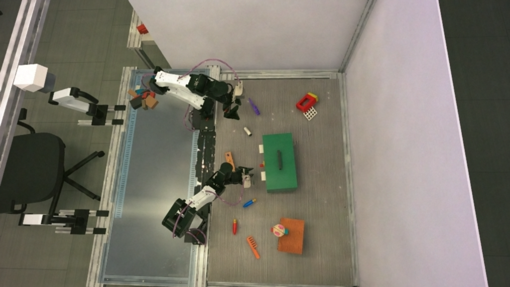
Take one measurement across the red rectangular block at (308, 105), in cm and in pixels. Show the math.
Actual span ~ 11.6 cm
Edge pixels: (303, 112), (317, 97)
Span in pixels = sqrt((317 - 303)**2 + (112 - 97)**2) = 21 px
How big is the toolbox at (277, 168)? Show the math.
Actual span ~ 29.7 cm
Edge pixels: (274, 134), (280, 192)
Span in pixels = sqrt((280 - 274)**2 + (192 - 134)**2) = 58 px
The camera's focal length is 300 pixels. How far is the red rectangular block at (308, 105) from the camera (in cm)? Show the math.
Distance from the camera = focal length * actual span / span in pixels = 300 * 11.6 / 21 = 165.7 cm
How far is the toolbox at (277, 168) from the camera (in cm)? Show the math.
Distance from the camera = focal length * actual span / span in pixels = 300 * 29.7 / 58 = 153.6 cm
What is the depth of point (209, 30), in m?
1.483
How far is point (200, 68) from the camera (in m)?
1.844
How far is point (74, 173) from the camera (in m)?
2.470
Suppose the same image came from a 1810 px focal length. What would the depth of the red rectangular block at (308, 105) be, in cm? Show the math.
Distance from the camera = focal length * actual span / span in pixels = 1810 * 11.6 / 21 = 999.8 cm
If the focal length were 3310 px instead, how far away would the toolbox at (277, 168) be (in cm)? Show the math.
Distance from the camera = focal length * actual span / span in pixels = 3310 * 29.7 / 58 = 1694.9 cm
